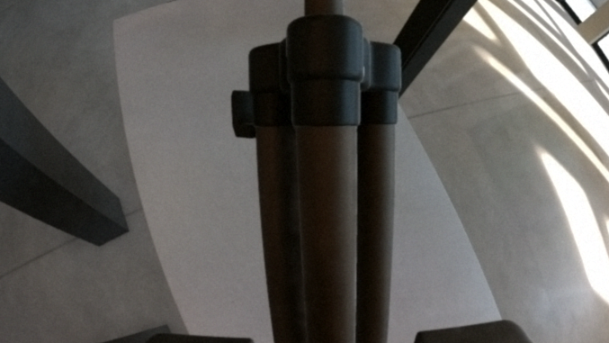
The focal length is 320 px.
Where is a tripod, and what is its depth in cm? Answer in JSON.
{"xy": [325, 213], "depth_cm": 9.4}
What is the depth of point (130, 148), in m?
0.361
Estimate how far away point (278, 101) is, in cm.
11.5
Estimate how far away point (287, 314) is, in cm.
14.7
